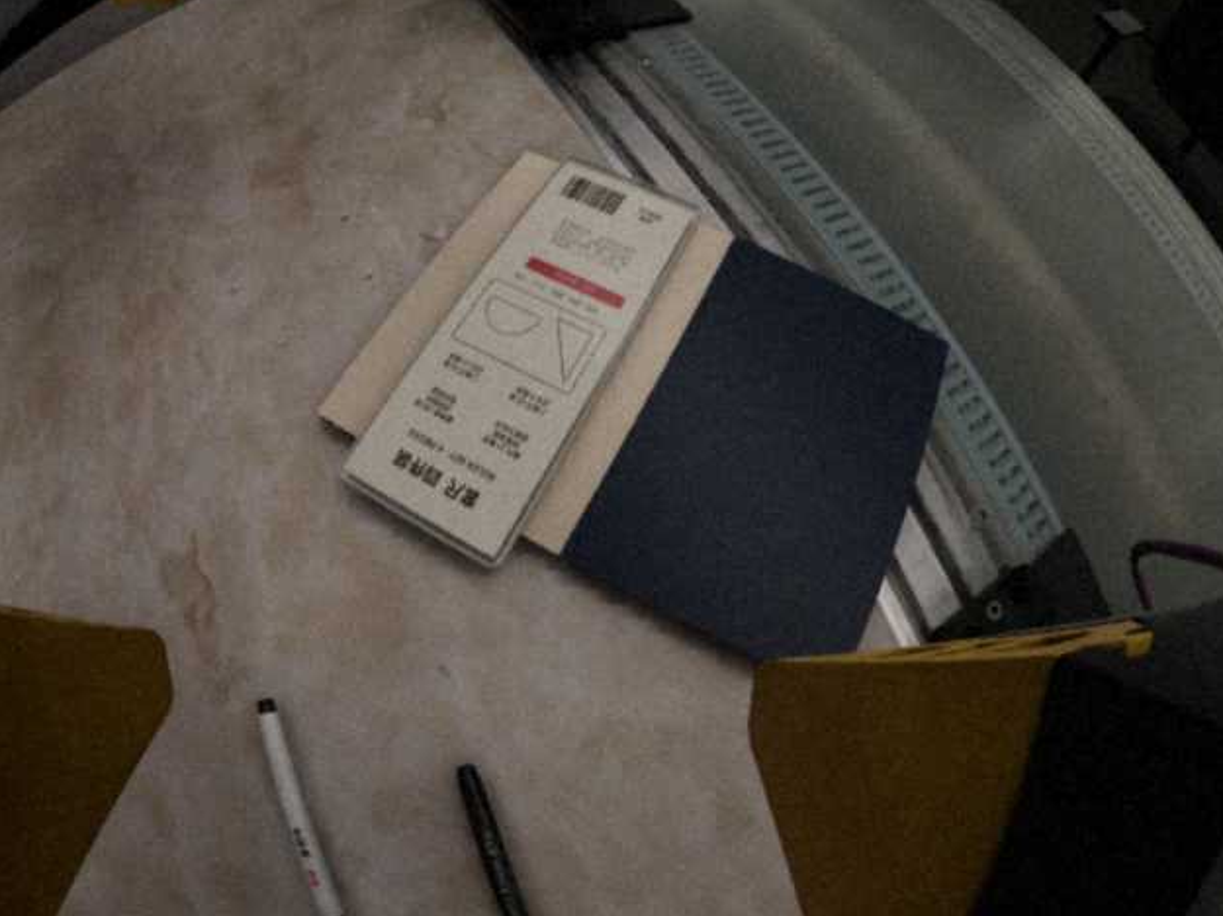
* **the white packet measured width:** 8 centimetres.
* **the black pen located at (480, 819) depth:** 20 centimetres.
* **the dark blue book located at (793, 380) camera distance:** 26 centimetres.
